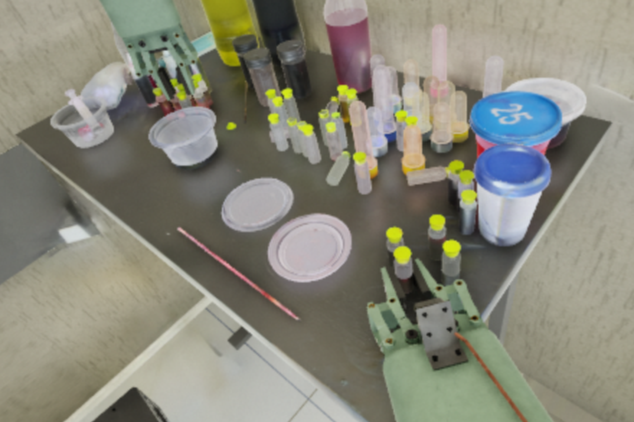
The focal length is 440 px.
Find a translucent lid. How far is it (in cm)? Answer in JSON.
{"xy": [252, 209], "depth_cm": 59.6}
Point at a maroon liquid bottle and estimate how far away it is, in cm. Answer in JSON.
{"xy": [350, 18], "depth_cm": 66.8}
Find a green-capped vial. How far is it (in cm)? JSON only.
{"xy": [464, 222], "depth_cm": 49.4}
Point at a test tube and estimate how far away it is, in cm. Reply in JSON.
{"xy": [412, 160], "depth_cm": 57.5}
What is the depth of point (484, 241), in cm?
49.8
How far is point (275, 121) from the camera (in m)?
0.646
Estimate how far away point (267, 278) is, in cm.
50.9
